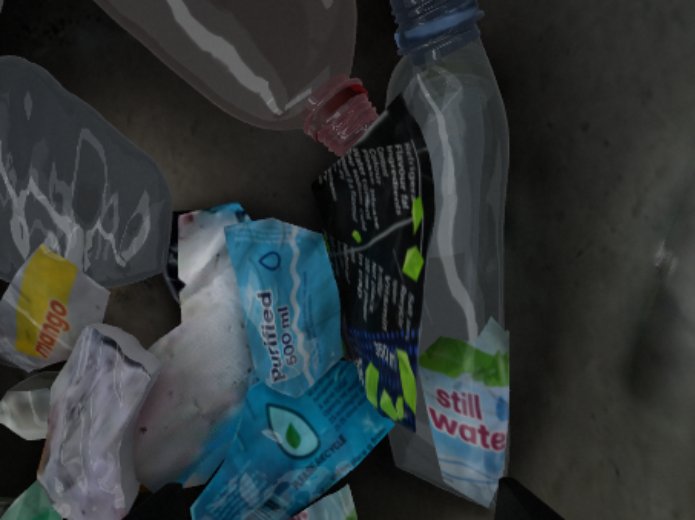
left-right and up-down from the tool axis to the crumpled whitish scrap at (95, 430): Left: 10.5 centimetres, down: 4.7 centimetres.
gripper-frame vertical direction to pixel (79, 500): Down.
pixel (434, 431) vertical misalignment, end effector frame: Down: 4.5 centimetres.
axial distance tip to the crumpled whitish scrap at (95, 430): 8.5 centimetres.
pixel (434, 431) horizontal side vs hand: Right.
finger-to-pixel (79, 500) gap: 16.3 centimetres.
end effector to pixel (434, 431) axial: 7.7 centimetres.
